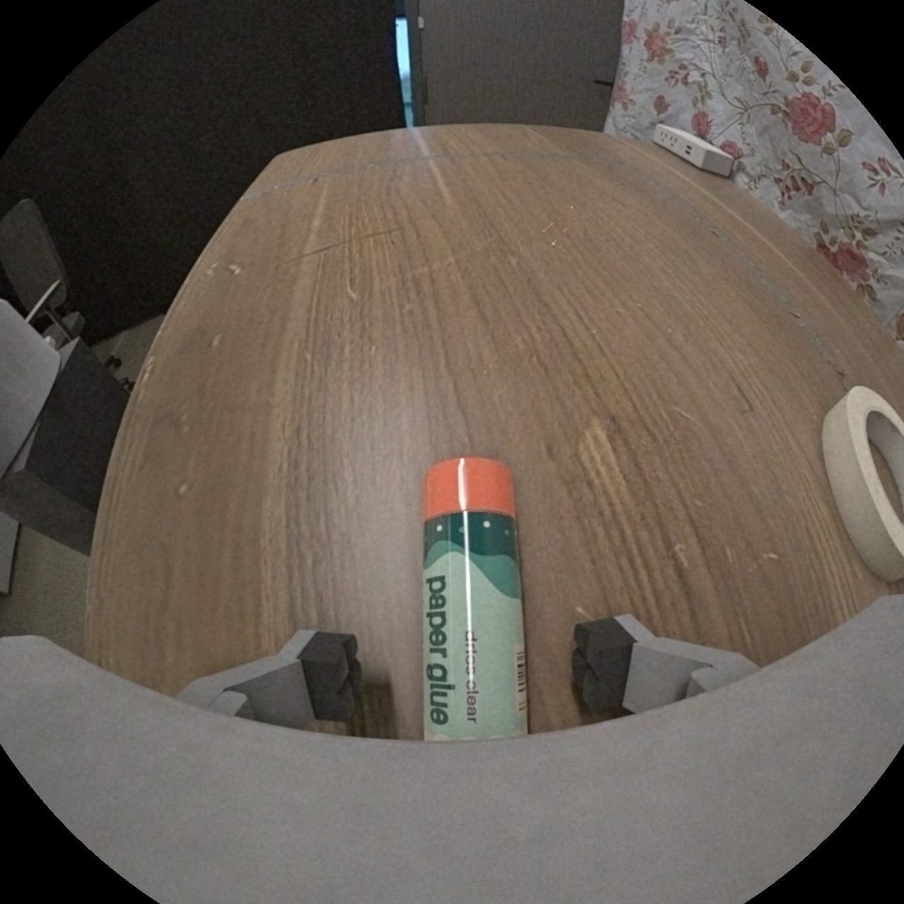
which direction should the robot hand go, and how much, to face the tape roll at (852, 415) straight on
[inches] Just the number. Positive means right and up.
[8.1, 2.8]

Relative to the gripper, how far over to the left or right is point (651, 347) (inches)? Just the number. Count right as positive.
3.7

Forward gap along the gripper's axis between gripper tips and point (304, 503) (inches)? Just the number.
1.6

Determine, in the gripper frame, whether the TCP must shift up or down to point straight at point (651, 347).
up

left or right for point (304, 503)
left

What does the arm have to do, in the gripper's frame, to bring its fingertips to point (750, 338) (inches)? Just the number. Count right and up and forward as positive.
[7.0, 4.7, 3.2]

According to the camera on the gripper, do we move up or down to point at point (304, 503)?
up

